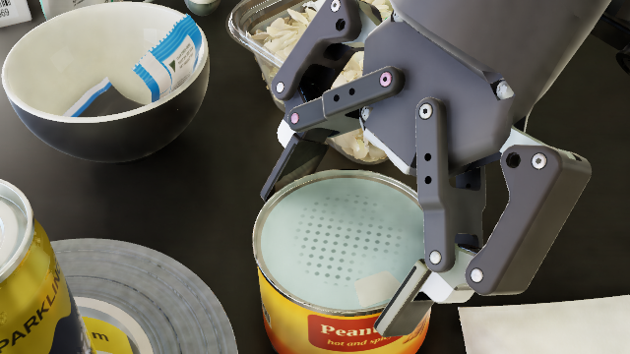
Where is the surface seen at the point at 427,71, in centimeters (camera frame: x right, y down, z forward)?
(4.6, -4.3, 29.9)

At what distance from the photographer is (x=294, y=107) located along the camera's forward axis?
34.7cm

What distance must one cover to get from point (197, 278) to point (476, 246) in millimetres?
124

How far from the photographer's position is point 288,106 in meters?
0.36

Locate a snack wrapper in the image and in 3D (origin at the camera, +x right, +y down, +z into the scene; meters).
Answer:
(155, 69), at (-0.083, -0.056, 0.383)

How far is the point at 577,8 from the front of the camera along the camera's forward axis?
262 millimetres

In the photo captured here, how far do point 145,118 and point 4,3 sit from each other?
23.9 cm

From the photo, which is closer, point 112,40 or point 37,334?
point 37,334

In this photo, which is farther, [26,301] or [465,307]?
[465,307]

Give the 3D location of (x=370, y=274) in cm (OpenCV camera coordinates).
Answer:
(2.4, 4.2, 32.0)

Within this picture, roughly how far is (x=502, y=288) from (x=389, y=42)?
4.47 inches

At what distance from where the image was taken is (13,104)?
40.1cm

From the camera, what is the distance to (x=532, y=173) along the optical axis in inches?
10.29

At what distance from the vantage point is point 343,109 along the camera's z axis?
1.053 ft

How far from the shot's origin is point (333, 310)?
304 mm

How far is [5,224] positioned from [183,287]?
0.363ft

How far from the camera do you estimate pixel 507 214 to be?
0.874ft

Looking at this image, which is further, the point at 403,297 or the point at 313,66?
the point at 313,66
